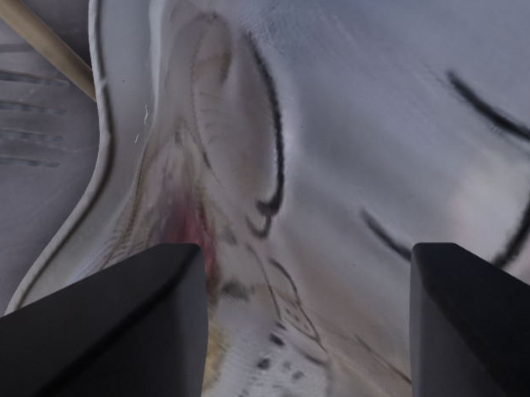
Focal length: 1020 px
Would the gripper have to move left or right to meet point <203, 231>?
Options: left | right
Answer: left
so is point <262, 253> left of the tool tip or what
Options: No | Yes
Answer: Yes
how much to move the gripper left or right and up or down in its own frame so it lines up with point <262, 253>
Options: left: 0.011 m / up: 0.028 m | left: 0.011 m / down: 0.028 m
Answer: left: 0.011 m / down: 0.028 m
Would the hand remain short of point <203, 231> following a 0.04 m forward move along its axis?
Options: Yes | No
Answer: Yes
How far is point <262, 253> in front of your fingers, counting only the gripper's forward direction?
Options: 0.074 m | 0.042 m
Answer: 0.074 m
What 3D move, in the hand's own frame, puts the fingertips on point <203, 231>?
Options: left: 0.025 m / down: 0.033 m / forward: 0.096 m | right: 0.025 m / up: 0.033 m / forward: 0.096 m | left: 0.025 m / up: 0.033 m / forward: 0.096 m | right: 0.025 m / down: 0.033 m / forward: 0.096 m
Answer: left: 0.025 m / down: 0.033 m / forward: 0.096 m
